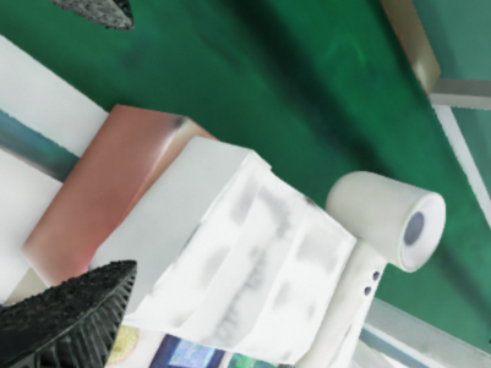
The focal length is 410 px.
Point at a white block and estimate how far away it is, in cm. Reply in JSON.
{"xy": [266, 303], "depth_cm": 30.6}
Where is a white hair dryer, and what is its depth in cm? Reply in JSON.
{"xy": [370, 209], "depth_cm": 38.6}
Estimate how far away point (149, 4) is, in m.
0.417
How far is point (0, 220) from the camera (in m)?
0.361
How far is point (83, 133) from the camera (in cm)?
39.5
